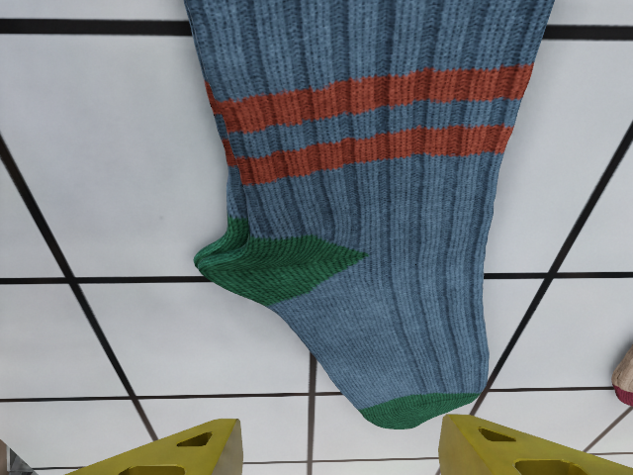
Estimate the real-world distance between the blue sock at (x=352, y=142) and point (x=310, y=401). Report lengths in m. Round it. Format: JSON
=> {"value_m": 0.18}
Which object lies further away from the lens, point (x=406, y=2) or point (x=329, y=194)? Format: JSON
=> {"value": "point (x=329, y=194)"}
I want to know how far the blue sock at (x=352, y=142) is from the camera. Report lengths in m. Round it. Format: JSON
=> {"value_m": 0.13}
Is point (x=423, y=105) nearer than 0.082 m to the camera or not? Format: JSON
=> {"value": false}
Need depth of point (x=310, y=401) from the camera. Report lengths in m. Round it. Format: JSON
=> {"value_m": 0.27}
